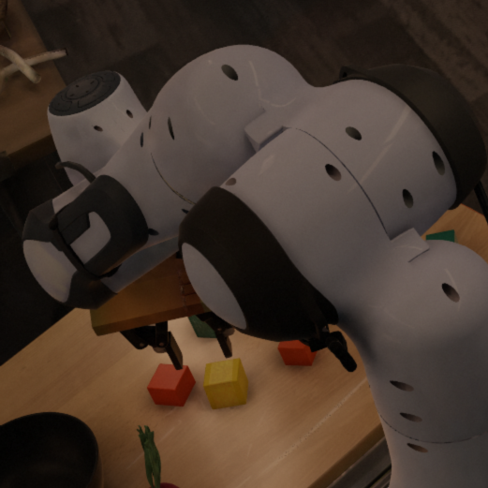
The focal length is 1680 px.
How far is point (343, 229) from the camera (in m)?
1.050
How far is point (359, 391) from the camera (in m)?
1.760
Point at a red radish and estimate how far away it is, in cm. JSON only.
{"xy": [145, 441], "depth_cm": 164.4}
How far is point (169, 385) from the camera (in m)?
1.805
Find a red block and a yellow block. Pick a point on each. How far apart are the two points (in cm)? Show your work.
Red block: pixel (165, 393), depth ~ 180.8 cm
Yellow block: pixel (231, 377), depth ~ 177.9 cm
Offset in the image plane ~ 7.6 cm
Depth offset = 180.8 - 177.9 = 2.9 cm
Distance = sqrt(offset in the image plane**2 + depth offset**2) = sqrt(7.6**2 + 2.9**2) = 8.1 cm
